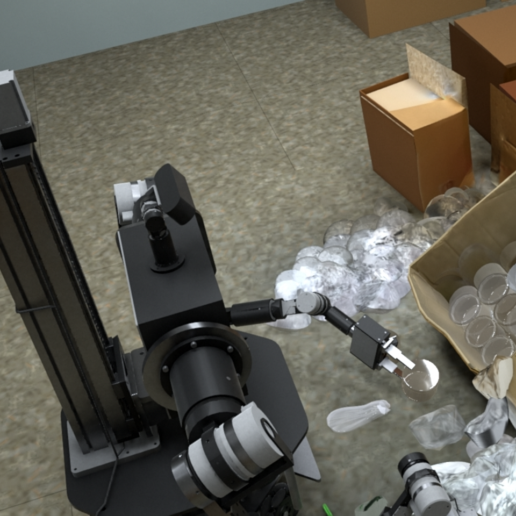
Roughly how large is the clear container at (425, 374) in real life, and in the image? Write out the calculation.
Actual size ≈ 10.9 cm
Edges: (419, 402), (422, 358)
Apparent size = √((422 − 419)² + (402 − 358)²) = 44 px
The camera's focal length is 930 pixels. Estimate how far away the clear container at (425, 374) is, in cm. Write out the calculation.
Distance from the camera = focal length × actual size ÷ apparent size = 930 × 10.9 ÷ 44 = 230.4 cm
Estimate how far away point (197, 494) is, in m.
1.51
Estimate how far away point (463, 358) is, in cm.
223.7
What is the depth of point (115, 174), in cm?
359.2
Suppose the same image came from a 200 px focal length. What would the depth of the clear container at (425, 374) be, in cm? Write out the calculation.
Distance from the camera = focal length × actual size ÷ apparent size = 200 × 10.9 ÷ 44 = 49.5 cm
